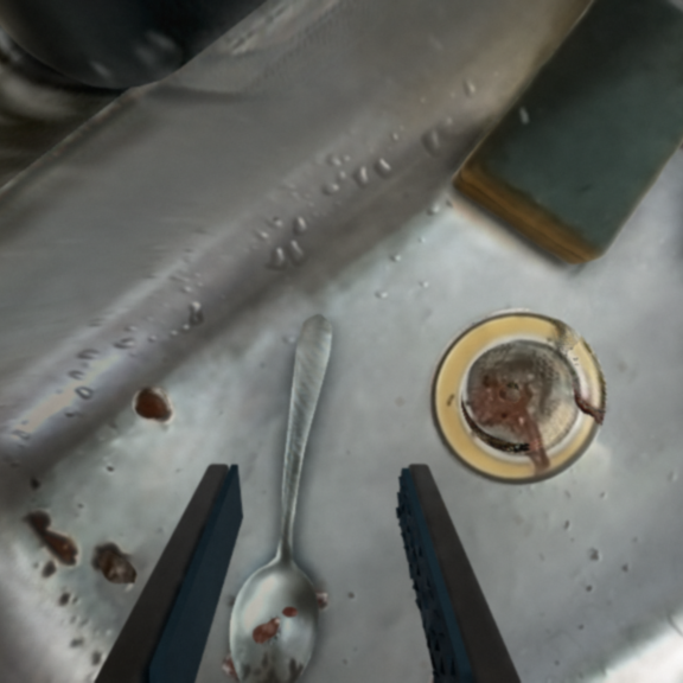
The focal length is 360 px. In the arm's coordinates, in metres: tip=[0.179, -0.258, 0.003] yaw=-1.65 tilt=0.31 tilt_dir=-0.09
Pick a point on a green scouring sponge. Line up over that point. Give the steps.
Green scouring sponge: pixel (595, 96)
Spot straight below the gripper: (323, 424)
Gap right in the image: about 0.125 m
Gap up in the image: about 0.156 m
Image right, in the arm's axes = (cos(yaw), sin(yaw)) = (cos(-1.65), sin(-1.65)) = (-0.079, -0.997)
Image up, in the arm's axes = (-sin(yaw), cos(yaw)) = (0.997, -0.079)
Move = gap right * image right + gap up * image up = 0.125 * (-0.079, -0.997) + 0.156 * (0.997, -0.079) = (0.146, -0.137) m
Goal = tip + move = (0.179, -0.258) + (0.146, -0.137) = (0.325, -0.395) m
Distance to move = sqrt(0.146^2 + (-0.137)^2) = 0.200 m
Already lined up (within 0.02 m)? 0.200 >= 0.02, so no
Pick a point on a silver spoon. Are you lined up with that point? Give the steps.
Silver spoon: pixel (267, 581)
Spot straight below the gripper: (323, 424)
Gap right in the image: about -0.030 m
Gap up in the image: about -0.081 m
Image right, in the arm's axes = (cos(yaw), sin(yaw)) = (cos(-1.65), sin(-1.65)) = (-0.079, -0.997)
Image up, in the arm's axes = (-sin(yaw), cos(yaw)) = (0.997, -0.079)
Move = gap right * image right + gap up * image up = -0.030 * (-0.079, -0.997) + (-0.081) * (0.997, -0.079) = (-0.078, 0.036) m
Goal = tip + move = (0.179, -0.258) + (-0.078, 0.036) = (0.101, -0.222) m
Distance to move = sqrt((-0.078)^2 + 0.036^2) = 0.086 m
Lined up (within 0.02 m)? 0.086 >= 0.02, so no
